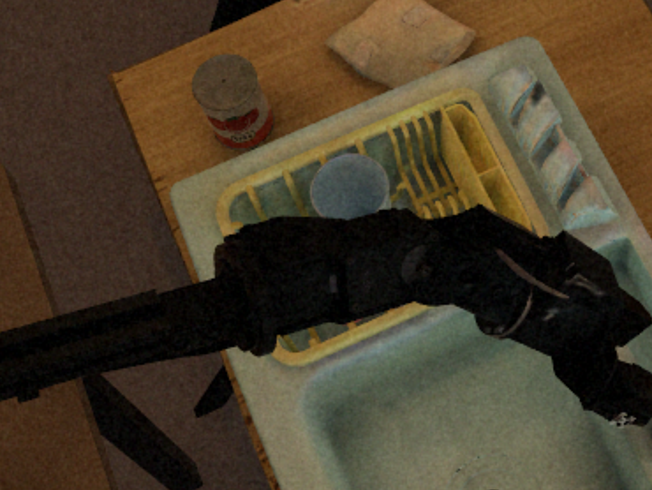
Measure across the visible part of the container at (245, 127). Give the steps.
Actual size: about 4.4 cm
Opposite edges: (206, 116), (262, 88)
Size in the image = sqrt((262 - 206)^2 + (116 - 88)^2) = 63 px
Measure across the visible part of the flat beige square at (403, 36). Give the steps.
Actual size: about 7.6 cm
Opposite edges: (363, 77), (433, 7)
Size in the image = sqrt((433 - 363)^2 + (77 - 7)^2) = 99 px
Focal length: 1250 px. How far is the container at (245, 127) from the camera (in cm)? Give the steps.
Depth = focal length * actual size / size in the image = 1250 * 4.4 / 63 = 87.3 cm
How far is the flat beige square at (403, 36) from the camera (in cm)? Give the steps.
Depth = focal length * actual size / size in the image = 1250 * 7.6 / 99 = 96.0 cm
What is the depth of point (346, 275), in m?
0.532
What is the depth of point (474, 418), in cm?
78.7
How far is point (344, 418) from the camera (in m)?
0.791
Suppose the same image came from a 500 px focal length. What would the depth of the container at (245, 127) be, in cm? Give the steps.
Depth = focal length * actual size / size in the image = 500 * 4.4 / 63 = 34.9 cm
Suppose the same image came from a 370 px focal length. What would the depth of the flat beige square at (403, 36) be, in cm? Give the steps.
Depth = focal length * actual size / size in the image = 370 * 7.6 / 99 = 28.4 cm
